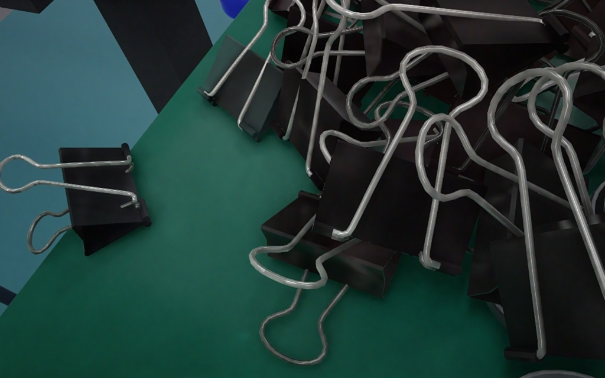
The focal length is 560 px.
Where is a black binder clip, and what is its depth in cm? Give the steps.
Position in the image: (555, 275)
Endpoints: (546, 69), (546, 355)
Size in pixels = 355 - 69 = 286 px
True size ≈ 6.2 cm
Distance = focal length · true size / size in pixels = 560 · 6.2 / 286 = 12.1 cm
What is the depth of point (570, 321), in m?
0.112
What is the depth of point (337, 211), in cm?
14.4
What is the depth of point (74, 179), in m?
0.199
